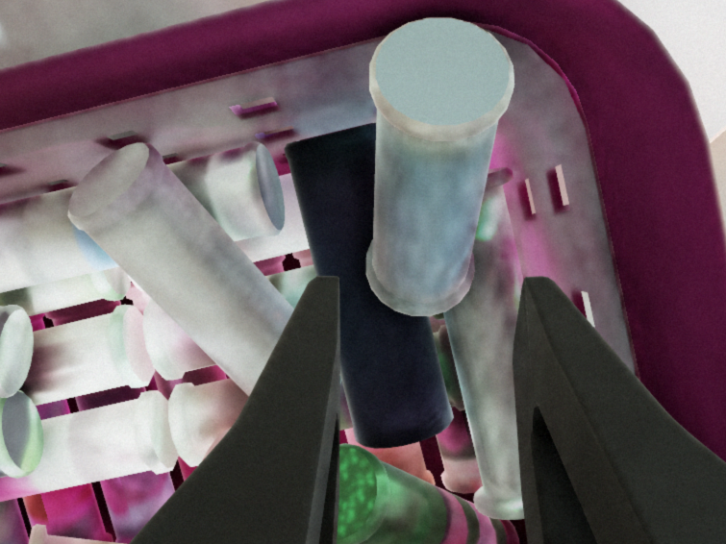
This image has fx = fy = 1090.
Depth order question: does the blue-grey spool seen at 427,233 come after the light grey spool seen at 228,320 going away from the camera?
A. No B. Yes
A.
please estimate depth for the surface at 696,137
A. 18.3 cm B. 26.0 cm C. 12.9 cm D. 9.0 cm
C.
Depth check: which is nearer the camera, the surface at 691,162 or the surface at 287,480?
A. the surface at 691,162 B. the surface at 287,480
B.
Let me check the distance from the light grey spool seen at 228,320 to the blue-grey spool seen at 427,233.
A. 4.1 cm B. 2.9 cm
A.
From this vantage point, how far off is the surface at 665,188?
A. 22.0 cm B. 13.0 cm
B.
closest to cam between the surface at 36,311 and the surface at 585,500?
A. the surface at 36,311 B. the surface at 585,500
B.
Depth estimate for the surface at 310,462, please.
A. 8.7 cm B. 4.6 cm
A.
